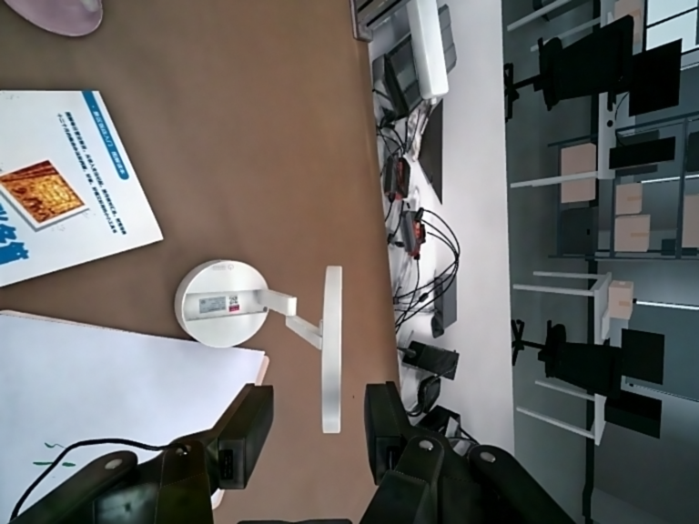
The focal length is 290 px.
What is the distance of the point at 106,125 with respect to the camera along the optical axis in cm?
32.0

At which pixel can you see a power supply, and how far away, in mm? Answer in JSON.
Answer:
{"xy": [402, 87], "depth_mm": 631}

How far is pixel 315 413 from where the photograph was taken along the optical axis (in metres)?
0.545

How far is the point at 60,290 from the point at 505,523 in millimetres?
420

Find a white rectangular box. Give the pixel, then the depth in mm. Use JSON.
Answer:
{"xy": [430, 46], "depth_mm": 640}

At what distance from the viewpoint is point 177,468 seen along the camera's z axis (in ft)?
0.293

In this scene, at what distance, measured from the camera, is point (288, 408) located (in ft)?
1.661

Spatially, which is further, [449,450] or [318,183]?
[318,183]

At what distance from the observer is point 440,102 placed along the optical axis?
0.804 metres

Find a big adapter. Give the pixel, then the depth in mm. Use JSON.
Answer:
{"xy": [434, 361], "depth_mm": 756}

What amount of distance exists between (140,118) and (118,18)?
0.354 feet

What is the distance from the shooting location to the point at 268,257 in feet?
1.543

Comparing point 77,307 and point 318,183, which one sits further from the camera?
point 318,183

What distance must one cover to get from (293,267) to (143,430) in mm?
289

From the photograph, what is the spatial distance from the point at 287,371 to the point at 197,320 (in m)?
0.193

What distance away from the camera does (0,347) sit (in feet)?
0.924

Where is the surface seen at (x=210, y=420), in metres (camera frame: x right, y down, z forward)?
(-0.196, 0.224, 0.415)

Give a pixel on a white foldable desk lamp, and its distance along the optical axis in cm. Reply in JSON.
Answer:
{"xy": [226, 312], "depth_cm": 40.4}

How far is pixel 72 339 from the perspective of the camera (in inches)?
12.41

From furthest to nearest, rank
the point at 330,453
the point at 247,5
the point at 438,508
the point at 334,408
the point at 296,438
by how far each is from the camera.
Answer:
the point at 330,453 > the point at 296,438 > the point at 247,5 > the point at 334,408 > the point at 438,508

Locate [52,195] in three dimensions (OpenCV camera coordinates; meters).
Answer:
(-0.297, -0.067, 0.293)
